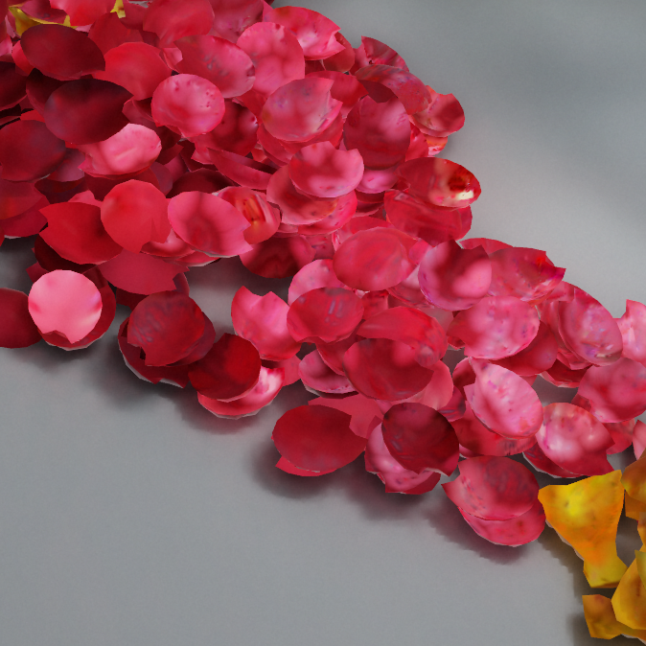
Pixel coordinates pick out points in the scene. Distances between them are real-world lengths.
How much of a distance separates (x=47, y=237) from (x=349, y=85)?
210 millimetres

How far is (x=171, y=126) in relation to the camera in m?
1.190

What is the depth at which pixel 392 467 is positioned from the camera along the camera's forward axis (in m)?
1.159

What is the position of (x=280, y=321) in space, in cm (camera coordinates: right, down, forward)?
(-2.3, -0.1, 119.9)

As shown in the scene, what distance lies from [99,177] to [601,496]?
31.9 cm

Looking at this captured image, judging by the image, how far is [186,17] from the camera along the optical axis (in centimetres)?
124.7

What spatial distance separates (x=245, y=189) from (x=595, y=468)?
241 millimetres

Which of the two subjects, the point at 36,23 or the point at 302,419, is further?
the point at 36,23

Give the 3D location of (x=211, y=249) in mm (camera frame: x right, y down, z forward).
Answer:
(-59, -39, 1172)

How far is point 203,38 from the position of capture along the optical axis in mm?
1239

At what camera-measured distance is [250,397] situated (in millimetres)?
1180

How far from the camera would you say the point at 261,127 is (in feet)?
4.065

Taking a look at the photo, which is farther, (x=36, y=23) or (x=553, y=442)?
(x=36, y=23)

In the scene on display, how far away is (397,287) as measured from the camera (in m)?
1.204

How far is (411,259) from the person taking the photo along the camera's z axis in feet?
3.976

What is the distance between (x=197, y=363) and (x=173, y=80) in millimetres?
159

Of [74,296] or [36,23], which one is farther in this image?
[36,23]

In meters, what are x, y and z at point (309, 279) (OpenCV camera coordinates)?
(-0.008, -0.024, 1.222)

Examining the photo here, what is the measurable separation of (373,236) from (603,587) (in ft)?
0.729

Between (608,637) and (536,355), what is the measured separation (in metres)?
0.166

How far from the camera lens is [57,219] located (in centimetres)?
118.8
